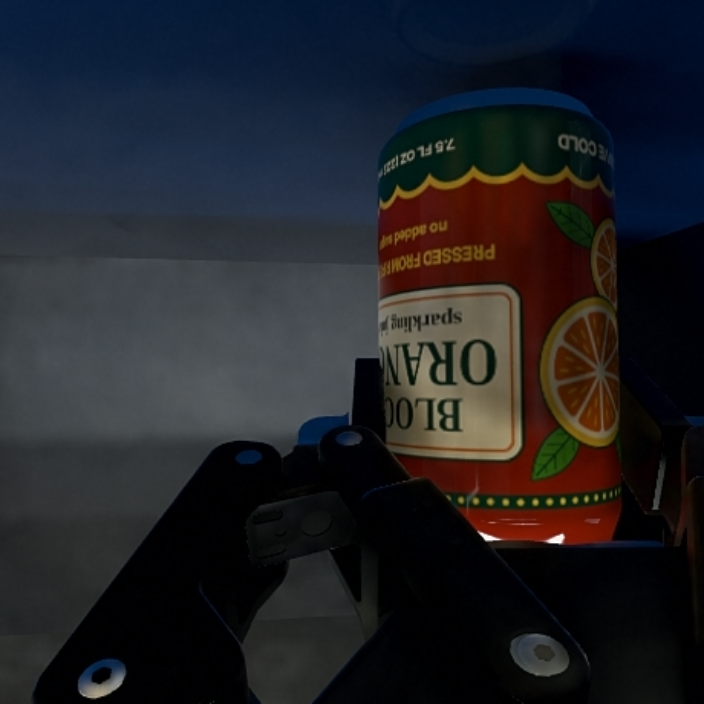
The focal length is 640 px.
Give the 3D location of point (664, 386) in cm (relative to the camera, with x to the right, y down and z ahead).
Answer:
(17.0, 1.9, 34.8)

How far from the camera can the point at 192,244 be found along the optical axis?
37.2 centimetres

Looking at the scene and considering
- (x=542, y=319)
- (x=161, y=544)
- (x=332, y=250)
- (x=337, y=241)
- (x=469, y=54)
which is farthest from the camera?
(x=332, y=250)

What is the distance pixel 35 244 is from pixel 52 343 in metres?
0.067

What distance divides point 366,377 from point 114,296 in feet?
1.011

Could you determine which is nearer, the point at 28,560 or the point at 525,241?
the point at 525,241

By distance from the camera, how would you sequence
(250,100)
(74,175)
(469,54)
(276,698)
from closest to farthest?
(469,54) < (250,100) < (74,175) < (276,698)

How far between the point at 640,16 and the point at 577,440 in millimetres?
91

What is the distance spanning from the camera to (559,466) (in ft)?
0.432

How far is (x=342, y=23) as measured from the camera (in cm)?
14.0

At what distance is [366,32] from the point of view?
14.4 centimetres

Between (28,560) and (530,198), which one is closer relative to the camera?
(530,198)

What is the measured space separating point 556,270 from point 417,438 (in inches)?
1.82

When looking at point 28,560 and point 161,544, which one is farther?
point 28,560

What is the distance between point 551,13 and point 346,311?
308 millimetres

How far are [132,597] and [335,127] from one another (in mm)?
154

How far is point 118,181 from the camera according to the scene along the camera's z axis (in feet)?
0.829

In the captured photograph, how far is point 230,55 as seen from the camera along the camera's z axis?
0.505ft

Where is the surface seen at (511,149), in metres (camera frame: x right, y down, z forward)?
(0.033, -0.042, 0.134)

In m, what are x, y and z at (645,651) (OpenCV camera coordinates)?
(0.036, 0.037, 0.079)

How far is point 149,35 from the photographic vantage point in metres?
0.145

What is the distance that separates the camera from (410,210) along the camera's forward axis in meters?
0.144

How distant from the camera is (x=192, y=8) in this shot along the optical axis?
134mm
